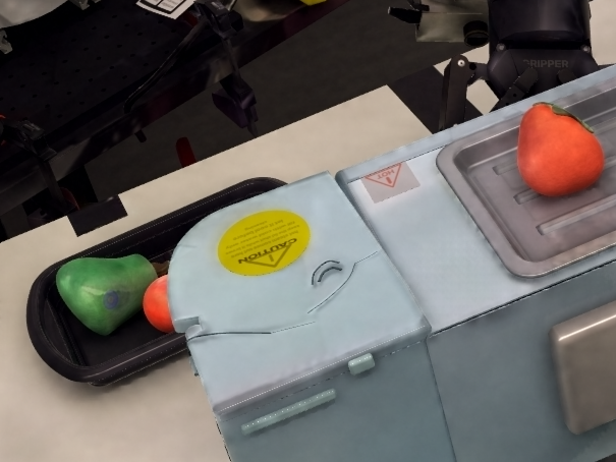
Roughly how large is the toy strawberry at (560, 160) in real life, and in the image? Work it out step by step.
True size ≈ 5.7 cm
Endpoints: (560, 107), (560, 195)
Size in pixels = 195 - 107 = 88 px
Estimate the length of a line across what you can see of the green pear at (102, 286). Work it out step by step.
True size ≈ 7.5 cm
Endpoints: (71, 310), (143, 256)
Size in pixels = sqrt((143 - 71)^2 + (310 - 256)^2) = 90 px
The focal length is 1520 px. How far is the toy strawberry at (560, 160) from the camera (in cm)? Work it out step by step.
Depth = focal length * true size / size in pixels = 1520 * 5.7 / 88 = 98.5 cm
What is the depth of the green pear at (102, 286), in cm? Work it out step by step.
Depth = focal length * true size / size in pixels = 1520 * 7.5 / 90 = 126.7 cm
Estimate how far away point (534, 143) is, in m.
0.967
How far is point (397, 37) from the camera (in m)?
2.842
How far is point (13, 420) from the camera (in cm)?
119.7
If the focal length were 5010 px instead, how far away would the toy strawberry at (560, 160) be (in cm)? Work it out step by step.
Depth = focal length * true size / size in pixels = 5010 * 5.7 / 88 = 324.5 cm
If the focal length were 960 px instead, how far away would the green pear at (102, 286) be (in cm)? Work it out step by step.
Depth = focal length * true size / size in pixels = 960 * 7.5 / 90 = 80.0 cm
